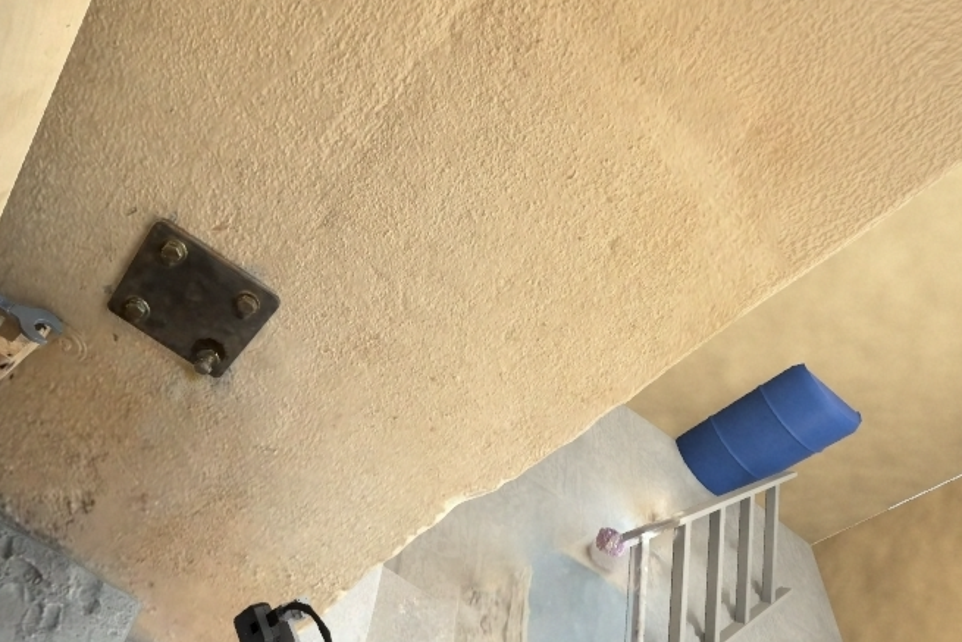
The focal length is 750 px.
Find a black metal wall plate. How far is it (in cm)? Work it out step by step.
Location: (176, 312)
Endpoints: (132, 263), (250, 340)
Span in the image = sqrt((250 - 132)^2 + (340 - 263)^2) = 141 px
Actual span ≈ 11.5 cm
Depth = focal length * actual span / span in the image = 750 * 11.5 / 141 = 61.2 cm
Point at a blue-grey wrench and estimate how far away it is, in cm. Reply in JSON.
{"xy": [25, 322], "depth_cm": 64.6}
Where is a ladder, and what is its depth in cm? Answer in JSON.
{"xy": [610, 542], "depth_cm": 206.9}
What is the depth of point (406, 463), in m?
0.729
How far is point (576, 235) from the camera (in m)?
0.555
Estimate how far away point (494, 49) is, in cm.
48.3
